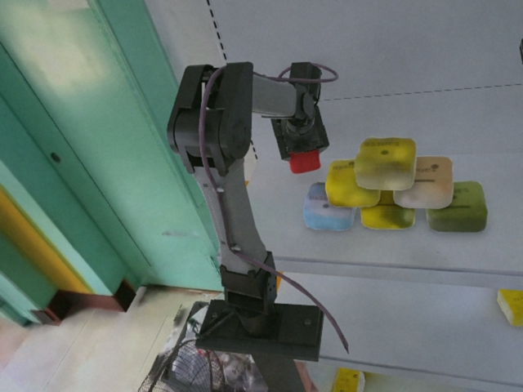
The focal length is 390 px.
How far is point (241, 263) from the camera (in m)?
0.603
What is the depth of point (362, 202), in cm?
78.6
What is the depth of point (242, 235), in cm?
57.6
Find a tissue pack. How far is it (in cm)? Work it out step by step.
Position in the image: (396, 167)
Opposite edges: (354, 163), (415, 163)
Span in the image = 415 - 354 = 61 px
Actual span ≈ 10.6 cm
Depth = focal length · actual span / span in the image = 390 · 10.6 / 61 = 67.8 cm
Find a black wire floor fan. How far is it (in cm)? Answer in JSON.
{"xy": [198, 369], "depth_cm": 89.9}
